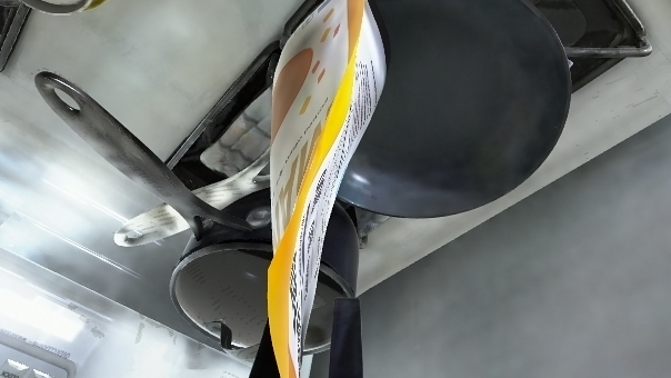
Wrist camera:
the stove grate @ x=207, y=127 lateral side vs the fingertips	left
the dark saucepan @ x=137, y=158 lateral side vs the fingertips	left
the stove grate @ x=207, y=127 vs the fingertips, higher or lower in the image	higher
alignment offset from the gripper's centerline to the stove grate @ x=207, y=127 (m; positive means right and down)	[-0.133, 0.016]
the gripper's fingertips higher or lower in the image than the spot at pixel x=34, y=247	lower
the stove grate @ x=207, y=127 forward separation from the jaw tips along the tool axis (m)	0.290
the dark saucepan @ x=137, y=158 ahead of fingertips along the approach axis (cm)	14.4
